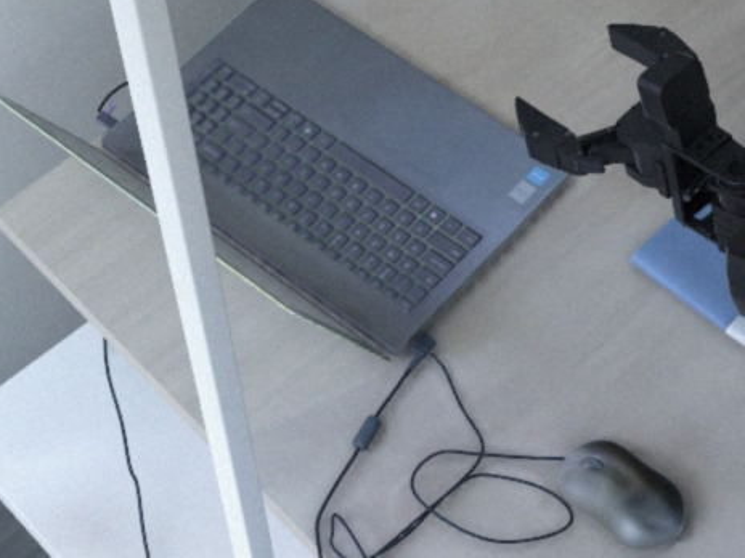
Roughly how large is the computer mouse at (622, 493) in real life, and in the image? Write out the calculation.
Physical size: about 11.5 cm
Endpoints: (570, 452), (675, 535)
Apparent size = sqrt((675 - 570)^2 + (535 - 452)^2) = 134 px
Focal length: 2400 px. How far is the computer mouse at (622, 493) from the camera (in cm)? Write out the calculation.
Distance = focal length * physical size / apparent size = 2400 * 11.5 / 134 = 206.0 cm
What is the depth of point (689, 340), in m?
2.10
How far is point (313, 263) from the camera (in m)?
2.14
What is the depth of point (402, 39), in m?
2.29
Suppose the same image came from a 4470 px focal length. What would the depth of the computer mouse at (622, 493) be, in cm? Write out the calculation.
Distance = focal length * physical size / apparent size = 4470 * 11.5 / 134 = 383.6 cm
